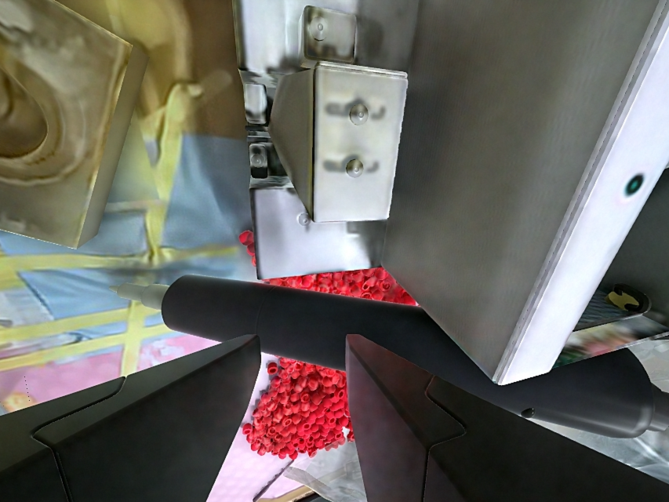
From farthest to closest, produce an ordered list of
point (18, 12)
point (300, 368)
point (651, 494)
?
point (300, 368)
point (18, 12)
point (651, 494)

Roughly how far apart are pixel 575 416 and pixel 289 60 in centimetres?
14.6

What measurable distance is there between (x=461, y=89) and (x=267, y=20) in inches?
2.34

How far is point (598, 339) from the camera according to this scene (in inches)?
3.32

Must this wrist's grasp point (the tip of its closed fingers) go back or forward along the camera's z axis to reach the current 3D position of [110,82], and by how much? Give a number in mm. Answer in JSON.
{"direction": "forward", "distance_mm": 29}

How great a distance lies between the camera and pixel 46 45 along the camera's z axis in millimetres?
98

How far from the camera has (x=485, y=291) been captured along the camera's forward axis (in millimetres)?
68

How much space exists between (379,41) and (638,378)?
0.135 metres

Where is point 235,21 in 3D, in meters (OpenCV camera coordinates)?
(-0.029, -0.066, 0.073)

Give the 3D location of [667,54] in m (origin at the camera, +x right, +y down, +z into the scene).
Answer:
(0.050, -0.029, 0.039)

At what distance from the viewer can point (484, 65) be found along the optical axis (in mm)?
63

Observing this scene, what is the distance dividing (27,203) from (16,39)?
6.6 centimetres

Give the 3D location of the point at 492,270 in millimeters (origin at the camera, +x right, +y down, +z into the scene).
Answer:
(40, 5, 66)

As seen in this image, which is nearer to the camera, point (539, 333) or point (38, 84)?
point (539, 333)

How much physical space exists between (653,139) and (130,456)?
0.310 feet

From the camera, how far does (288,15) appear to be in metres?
0.076

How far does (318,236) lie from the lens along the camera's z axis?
108mm

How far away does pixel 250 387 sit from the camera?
0.223 feet

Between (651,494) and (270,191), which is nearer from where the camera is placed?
(651,494)

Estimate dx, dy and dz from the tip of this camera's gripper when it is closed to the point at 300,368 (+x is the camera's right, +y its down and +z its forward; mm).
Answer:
(-21, 77, 152)

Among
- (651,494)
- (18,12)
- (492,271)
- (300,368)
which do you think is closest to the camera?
(651,494)

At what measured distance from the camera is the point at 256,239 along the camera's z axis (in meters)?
0.101

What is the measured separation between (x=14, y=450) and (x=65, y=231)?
0.148 m

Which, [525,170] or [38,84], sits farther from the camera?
[38,84]

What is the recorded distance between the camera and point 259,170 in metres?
0.101

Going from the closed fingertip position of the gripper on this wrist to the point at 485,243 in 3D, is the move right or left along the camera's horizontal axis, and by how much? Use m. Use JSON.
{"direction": "right", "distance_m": 0.049}

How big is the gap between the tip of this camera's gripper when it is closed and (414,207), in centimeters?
6.2
